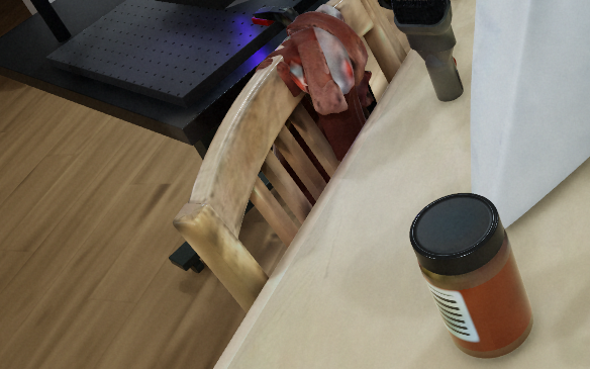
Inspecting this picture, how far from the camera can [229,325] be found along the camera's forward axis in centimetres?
189.7

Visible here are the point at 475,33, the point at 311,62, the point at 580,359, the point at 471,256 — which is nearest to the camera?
the point at 471,256

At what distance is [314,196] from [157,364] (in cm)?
105.0

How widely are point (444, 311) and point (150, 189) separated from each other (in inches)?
77.52

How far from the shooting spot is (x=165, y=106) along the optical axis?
3.806 feet

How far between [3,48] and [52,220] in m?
1.050

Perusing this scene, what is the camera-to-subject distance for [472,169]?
2.484 feet

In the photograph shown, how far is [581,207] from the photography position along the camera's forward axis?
72.3cm

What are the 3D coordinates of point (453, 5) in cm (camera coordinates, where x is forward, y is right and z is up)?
(111.0, 23.1, 26.2)

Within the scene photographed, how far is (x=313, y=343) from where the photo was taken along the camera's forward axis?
736mm

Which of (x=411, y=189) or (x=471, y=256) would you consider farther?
(x=411, y=189)

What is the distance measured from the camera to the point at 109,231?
2417mm

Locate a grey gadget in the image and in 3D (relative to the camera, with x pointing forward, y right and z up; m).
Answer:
(419,6), at (0.852, 0.140, 0.199)

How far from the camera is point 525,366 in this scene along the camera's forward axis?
623 millimetres

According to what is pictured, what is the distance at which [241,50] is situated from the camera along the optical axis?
1.161m

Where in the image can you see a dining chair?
(209,227)

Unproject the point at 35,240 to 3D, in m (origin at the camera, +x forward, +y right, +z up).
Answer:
(2.546, -0.815, -0.174)

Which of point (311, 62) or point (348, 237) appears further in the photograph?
point (311, 62)

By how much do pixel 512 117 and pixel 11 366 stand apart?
178.4cm

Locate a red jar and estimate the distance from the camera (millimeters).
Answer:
[493,312], 603 millimeters
